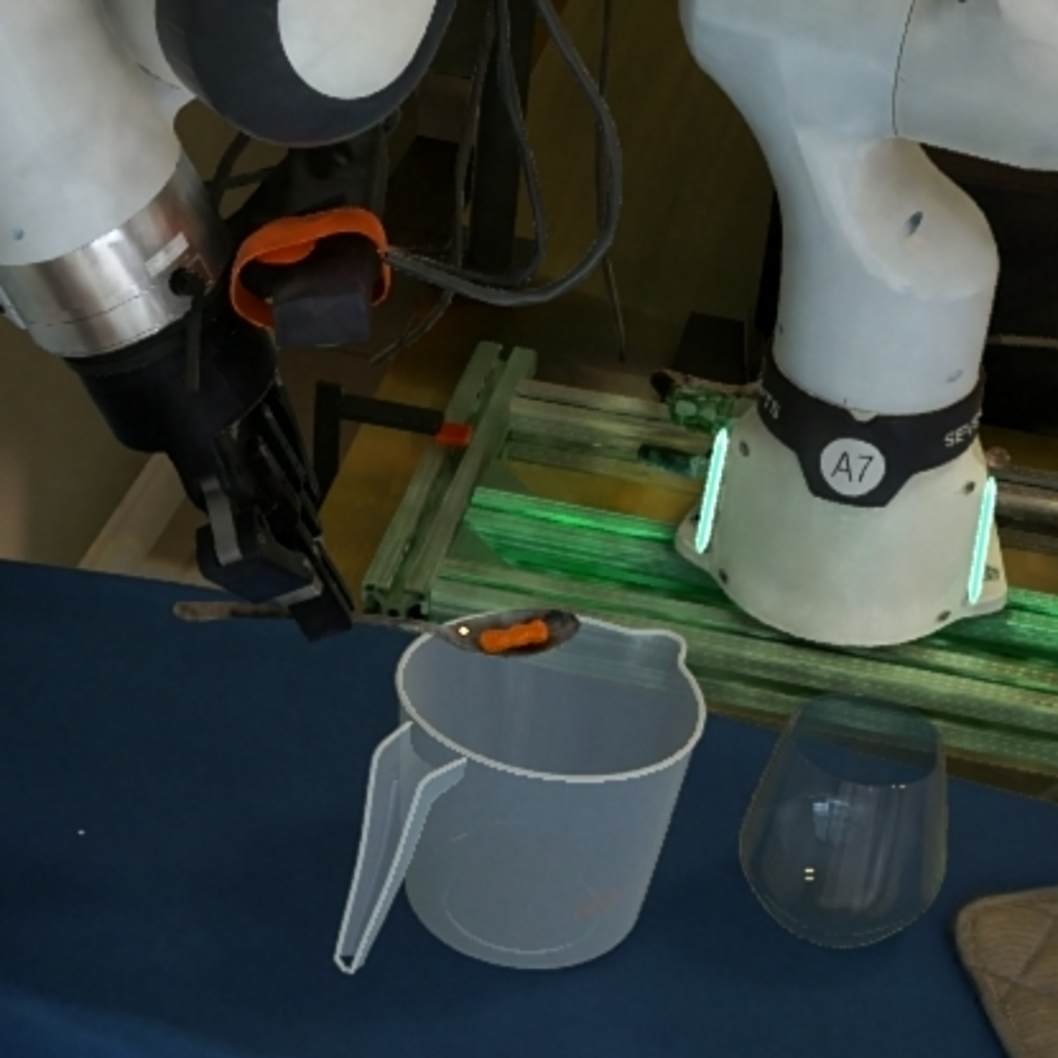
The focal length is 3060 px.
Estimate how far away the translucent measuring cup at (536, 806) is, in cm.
136.2
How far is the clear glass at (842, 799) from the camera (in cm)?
137.5
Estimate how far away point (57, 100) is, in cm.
111.2
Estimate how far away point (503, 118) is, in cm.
195.4
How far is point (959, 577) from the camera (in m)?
1.679
